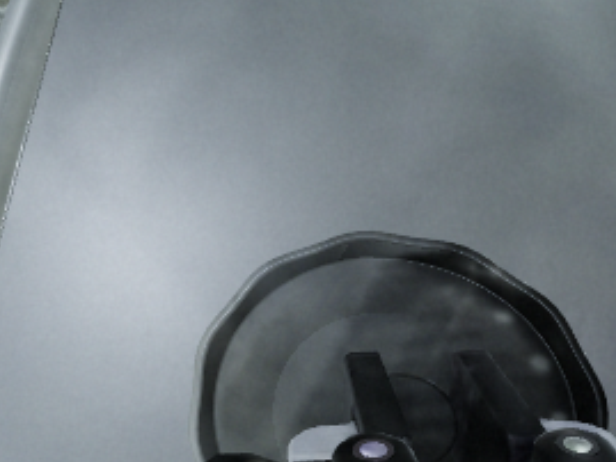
<question>please estimate depth for the spot at (591, 266)
Measure in centimetres. Reply in plain English.</question>
<answer>About 31.1 cm from the camera.</answer>
<question>What distance is the spot at (399, 101) from the camera at, in centimetres? Reply in plain English.</question>
<answer>32.5 cm from the camera.</answer>
<question>ok so the spot at (232, 380) and the spot at (42, 264), which one is further away from the camera in this shot
Reply in plain English.</question>
<answer>The spot at (42, 264) is further away.</answer>
<question>How far back from the lens is the spot at (133, 168), in centimetres? Reply in plain English.</question>
<answer>That's 31.2 cm.</answer>
<question>Guess how far the spot at (518, 186) is from the lens. Measure in centimetres. Reply in plain English.</question>
<answer>Looks like 31.8 cm.</answer>
<question>Has the spot at (308, 321) got more than 11 cm of space between it and the camera?</question>
<answer>Yes</answer>
